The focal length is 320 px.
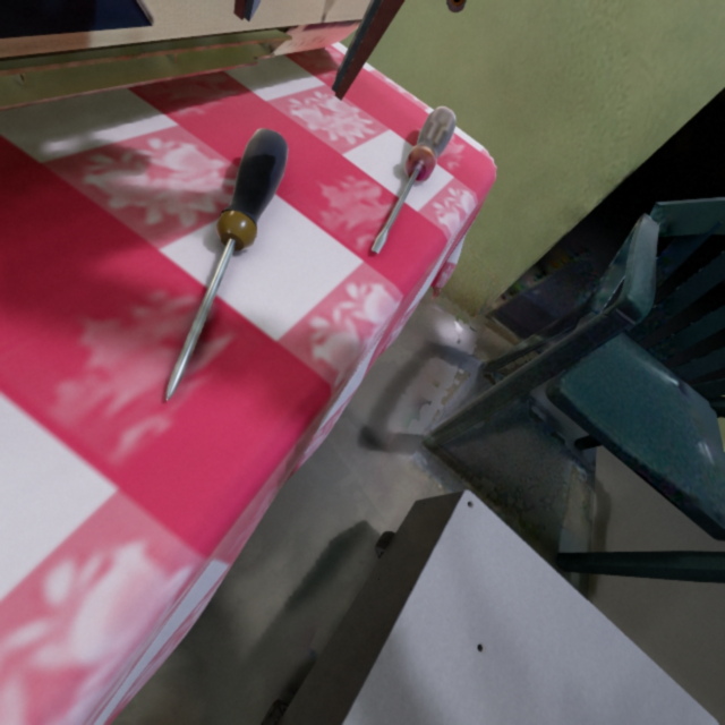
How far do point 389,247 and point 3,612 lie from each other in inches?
10.67

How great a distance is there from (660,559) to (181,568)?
109.5 cm

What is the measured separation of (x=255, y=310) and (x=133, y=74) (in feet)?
0.624

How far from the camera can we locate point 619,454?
2.231 ft

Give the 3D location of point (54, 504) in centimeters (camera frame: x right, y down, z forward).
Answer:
(-11.7, 5.4, 12.1)

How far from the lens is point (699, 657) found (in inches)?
39.58

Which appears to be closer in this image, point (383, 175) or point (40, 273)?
point (40, 273)

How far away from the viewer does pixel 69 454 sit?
0.129 m

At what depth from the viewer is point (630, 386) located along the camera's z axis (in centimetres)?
77.5

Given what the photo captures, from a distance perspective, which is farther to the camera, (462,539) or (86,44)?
(462,539)

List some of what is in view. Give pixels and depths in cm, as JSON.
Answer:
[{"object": "brownish-grey handled screwdriver", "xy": [444, 120], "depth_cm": 32.9}, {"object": "dark teal plastic chair", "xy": [617, 416], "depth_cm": 70.2}]

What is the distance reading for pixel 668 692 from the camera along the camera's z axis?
1.734ft

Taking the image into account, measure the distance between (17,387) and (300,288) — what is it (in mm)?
142

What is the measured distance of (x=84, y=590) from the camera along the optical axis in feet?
0.370

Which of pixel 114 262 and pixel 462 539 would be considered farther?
pixel 462 539

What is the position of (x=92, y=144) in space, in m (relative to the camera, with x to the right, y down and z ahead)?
(-0.176, -0.142, 0.206)

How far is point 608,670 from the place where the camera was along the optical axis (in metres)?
0.514

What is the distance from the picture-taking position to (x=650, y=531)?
46.29 inches
